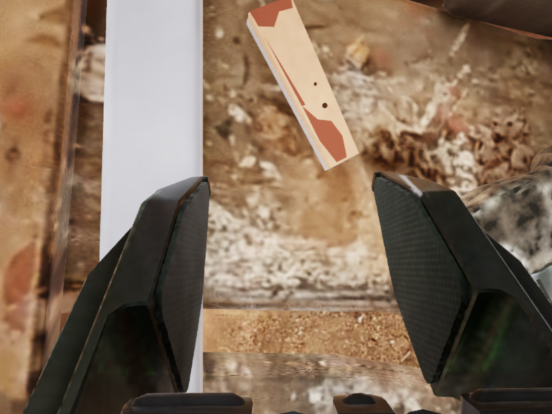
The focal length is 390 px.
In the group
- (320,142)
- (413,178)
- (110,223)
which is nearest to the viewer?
(413,178)

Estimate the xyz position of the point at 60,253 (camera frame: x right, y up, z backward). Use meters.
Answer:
(-0.087, -0.019, -0.159)

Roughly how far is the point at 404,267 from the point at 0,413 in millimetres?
158

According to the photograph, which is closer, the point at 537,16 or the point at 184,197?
the point at 184,197

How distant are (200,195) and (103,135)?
7.2cm

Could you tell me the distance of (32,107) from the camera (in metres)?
0.149

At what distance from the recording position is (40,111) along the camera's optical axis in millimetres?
149

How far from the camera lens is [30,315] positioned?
0.148m

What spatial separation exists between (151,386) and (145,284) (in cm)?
2.1

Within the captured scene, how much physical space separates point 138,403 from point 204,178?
78mm

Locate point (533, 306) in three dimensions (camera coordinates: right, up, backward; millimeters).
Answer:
(35, -13, -53)

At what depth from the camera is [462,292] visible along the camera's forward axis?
0.058 metres

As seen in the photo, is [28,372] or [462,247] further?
[28,372]

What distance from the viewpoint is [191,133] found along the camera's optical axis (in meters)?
0.145

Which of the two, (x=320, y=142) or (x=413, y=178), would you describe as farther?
(x=320, y=142)

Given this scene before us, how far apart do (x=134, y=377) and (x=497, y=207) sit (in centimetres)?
15.4

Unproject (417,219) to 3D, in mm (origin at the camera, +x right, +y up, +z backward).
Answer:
(27, -2, -74)

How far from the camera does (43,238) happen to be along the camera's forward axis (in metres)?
0.149

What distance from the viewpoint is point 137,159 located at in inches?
5.58

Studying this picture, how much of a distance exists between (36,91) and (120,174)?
0.159 ft

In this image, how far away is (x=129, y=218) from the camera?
14.1 cm

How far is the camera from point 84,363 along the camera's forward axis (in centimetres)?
4.8

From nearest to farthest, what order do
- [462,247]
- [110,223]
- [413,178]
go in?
1. [462,247]
2. [413,178]
3. [110,223]
